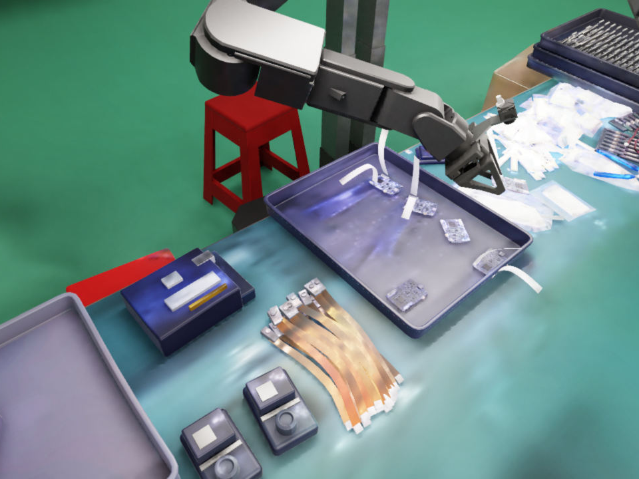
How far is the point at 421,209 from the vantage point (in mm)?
947

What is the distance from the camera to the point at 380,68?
2.474 ft

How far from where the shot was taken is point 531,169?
105.0 cm

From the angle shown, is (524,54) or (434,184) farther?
(524,54)

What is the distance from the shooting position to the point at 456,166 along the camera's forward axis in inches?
30.43

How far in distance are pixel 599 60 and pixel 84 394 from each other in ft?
4.38

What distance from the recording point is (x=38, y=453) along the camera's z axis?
56.7 cm

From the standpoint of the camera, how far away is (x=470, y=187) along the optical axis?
805 mm

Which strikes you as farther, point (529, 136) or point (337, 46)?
point (337, 46)

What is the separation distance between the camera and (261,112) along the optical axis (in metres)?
1.81

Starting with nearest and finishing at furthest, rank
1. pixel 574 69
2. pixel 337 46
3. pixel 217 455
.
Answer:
pixel 217 455, pixel 337 46, pixel 574 69

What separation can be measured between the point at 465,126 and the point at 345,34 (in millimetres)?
532

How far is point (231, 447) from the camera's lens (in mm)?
608

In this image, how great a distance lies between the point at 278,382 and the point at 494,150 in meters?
0.74

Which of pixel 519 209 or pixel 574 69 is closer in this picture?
pixel 519 209

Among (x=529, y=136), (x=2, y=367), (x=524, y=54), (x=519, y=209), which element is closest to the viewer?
(x=2, y=367)

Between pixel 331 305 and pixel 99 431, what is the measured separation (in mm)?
360

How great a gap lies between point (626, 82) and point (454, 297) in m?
0.88

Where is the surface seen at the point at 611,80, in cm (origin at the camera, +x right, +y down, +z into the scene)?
(72.4, -39.4, 122.6)

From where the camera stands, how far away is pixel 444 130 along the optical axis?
0.75 meters

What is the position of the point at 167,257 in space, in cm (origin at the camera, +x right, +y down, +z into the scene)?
(-40.1, 4.8, 131.0)

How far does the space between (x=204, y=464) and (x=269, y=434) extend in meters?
0.08

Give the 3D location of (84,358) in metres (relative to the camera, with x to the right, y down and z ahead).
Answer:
(-0.309, 0.156, 0.653)
